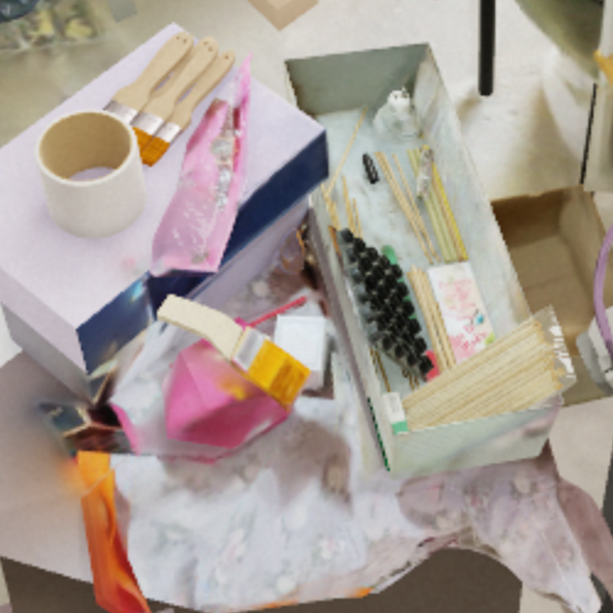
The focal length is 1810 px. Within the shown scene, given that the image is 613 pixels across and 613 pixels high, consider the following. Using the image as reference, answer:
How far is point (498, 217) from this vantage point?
120.51 inches

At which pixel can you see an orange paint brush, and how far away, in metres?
(180, 312), 1.525 metres

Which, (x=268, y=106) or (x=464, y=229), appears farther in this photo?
(x=464, y=229)

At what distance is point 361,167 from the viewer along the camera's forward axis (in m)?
1.83

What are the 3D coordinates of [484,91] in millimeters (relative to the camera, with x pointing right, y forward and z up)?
(328, 3335, 396)

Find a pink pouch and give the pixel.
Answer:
(185, 219)

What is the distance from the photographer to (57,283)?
154.5 centimetres

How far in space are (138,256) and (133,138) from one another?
0.329ft

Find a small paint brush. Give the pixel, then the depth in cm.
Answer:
(204, 60), 166.7 cm

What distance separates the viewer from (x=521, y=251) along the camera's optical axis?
3141 millimetres

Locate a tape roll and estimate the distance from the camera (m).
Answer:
(84, 214), 1.544 m

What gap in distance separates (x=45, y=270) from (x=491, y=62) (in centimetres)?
184.0

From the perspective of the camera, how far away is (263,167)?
1.61m

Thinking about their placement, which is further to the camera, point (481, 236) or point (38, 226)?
point (481, 236)

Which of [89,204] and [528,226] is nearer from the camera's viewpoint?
[89,204]

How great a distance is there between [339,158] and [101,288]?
383 mm

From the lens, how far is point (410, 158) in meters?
1.83

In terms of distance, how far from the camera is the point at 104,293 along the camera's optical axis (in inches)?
60.50

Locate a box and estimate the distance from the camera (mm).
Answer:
(91,310), 1527 mm

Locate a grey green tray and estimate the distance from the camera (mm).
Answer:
(339, 94), 1848 mm

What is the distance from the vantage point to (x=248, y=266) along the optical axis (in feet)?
5.50

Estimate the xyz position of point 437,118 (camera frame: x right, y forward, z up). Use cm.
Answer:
(13.1, 180.8, 18.7)

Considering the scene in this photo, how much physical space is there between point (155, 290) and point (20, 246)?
0.12 meters
